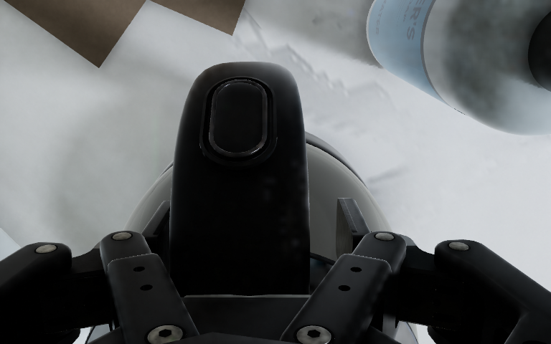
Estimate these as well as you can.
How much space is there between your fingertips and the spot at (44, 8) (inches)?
Distance is 8.6 in.

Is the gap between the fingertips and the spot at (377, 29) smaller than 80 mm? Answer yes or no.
No

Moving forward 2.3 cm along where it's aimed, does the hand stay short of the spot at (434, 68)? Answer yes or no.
No

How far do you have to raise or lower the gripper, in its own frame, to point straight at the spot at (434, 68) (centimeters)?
Move 5.5 cm up.

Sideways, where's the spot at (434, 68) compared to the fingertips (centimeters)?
Should be 6.4 cm right.

